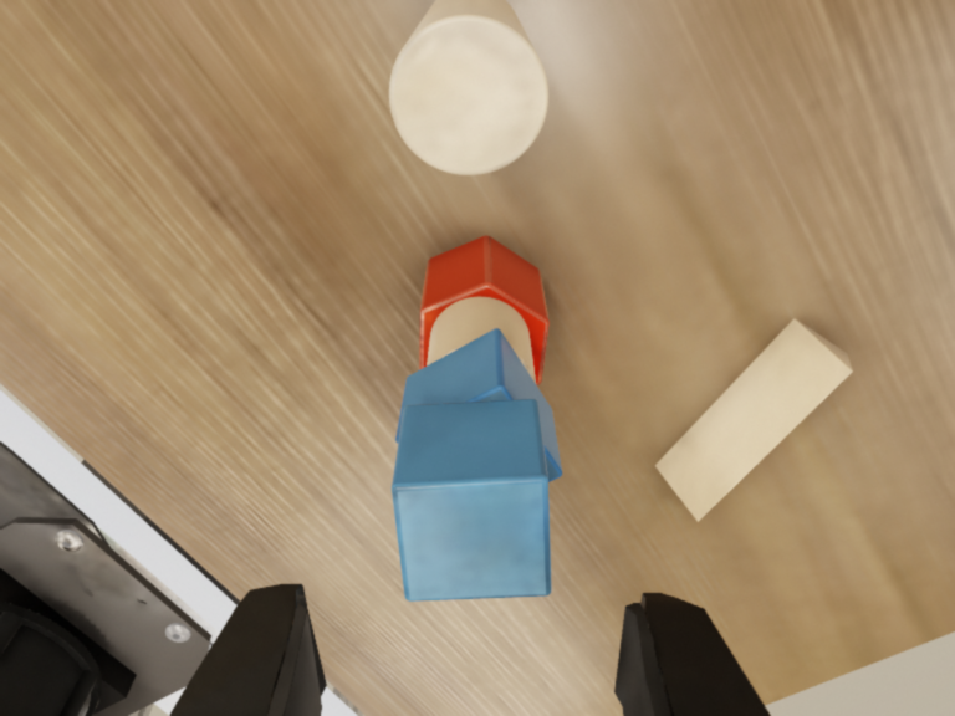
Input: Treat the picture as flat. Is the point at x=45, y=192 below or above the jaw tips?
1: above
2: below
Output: 1
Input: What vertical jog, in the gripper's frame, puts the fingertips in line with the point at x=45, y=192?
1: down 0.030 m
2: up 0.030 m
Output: 2
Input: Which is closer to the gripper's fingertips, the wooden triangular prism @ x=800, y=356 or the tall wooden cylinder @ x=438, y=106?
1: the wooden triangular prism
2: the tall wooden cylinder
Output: 2
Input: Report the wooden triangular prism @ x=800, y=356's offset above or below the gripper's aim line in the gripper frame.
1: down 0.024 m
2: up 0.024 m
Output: 1
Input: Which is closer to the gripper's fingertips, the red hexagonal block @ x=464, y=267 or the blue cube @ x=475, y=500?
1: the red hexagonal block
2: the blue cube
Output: 2
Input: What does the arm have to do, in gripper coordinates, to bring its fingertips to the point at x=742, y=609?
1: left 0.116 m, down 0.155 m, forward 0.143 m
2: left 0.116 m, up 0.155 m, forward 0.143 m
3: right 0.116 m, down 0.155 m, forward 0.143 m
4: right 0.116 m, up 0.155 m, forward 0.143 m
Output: 3
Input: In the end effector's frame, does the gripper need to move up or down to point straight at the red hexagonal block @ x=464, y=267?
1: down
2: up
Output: 2
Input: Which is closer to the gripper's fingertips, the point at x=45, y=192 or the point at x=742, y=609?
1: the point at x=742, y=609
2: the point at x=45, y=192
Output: 2
